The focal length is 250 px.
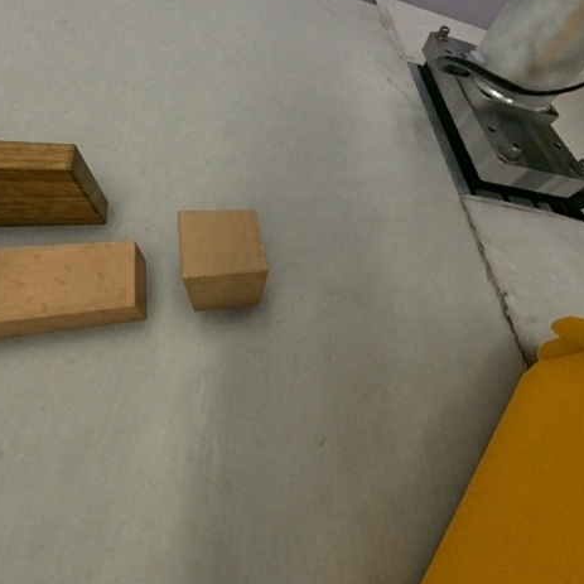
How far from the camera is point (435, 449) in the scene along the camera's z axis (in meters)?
0.103

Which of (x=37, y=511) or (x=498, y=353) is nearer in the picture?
(x=37, y=511)

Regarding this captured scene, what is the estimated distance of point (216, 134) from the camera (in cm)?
16.6

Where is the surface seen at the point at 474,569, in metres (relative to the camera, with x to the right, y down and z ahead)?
(0.056, 0.085, 0.073)

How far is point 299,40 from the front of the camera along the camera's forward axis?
0.841ft

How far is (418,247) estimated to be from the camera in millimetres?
157

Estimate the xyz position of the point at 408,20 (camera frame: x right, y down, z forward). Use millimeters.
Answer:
(155, -360, 351)

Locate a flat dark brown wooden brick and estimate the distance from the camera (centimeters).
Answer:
[1,199], 9.6 centimeters

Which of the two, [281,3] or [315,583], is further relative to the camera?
[281,3]

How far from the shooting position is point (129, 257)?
9.6cm

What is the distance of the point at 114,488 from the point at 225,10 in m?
0.379

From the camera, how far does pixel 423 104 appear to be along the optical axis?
0.252 m

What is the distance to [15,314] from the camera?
0.078m

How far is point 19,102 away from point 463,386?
284 millimetres

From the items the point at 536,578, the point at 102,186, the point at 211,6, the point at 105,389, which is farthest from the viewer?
the point at 211,6

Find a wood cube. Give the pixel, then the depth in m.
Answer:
(235,256), 0.089 m

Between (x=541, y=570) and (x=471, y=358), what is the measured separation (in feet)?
0.264

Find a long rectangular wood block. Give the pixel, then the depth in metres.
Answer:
(107, 286), 0.089 metres

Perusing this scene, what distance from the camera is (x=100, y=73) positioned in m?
0.169

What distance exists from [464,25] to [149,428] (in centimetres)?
62.9
